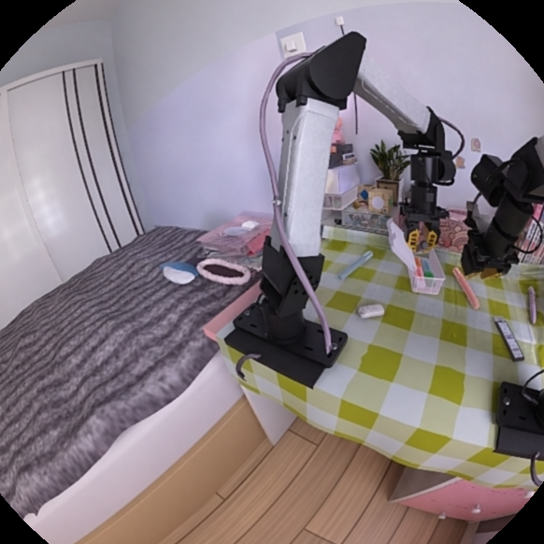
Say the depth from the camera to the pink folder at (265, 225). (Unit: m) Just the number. 0.905
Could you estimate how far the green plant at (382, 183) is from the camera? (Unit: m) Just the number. 0.576
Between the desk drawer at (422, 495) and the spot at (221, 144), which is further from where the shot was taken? spot at (221, 144)
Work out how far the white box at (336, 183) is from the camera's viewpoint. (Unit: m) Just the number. 0.553
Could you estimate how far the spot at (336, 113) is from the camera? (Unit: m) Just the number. 0.229
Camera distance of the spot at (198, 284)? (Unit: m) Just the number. 0.806
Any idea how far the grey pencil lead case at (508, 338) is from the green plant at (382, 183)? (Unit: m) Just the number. 0.496
